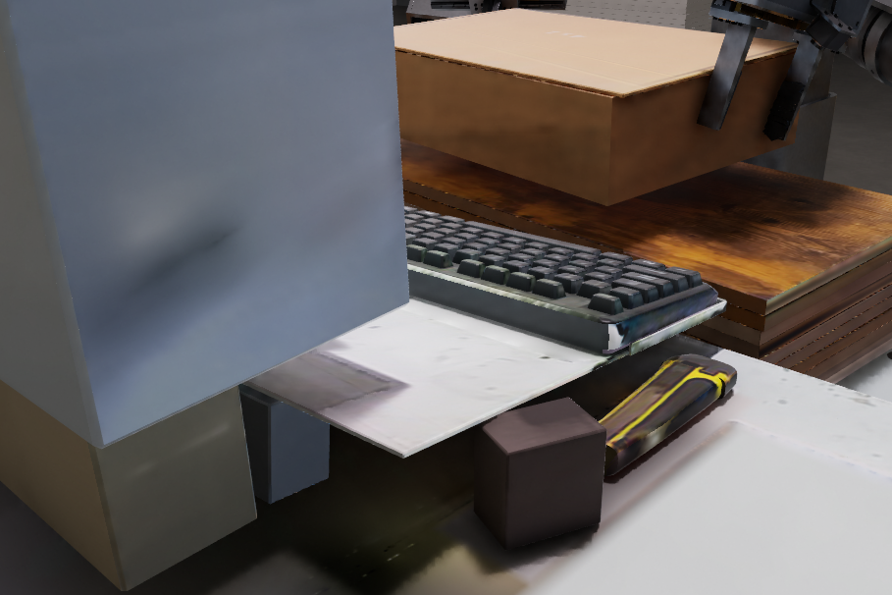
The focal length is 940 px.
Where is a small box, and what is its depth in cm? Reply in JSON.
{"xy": [523, 504], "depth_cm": 42.1}
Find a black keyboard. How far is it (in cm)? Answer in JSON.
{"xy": [472, 265], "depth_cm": 57.9}
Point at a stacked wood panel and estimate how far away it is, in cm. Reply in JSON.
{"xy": [704, 330], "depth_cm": 70.7}
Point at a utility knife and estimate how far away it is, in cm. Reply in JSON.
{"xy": [631, 427], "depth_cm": 49.2}
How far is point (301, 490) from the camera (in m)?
0.479
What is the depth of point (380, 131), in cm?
41.0
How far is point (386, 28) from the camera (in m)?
0.397
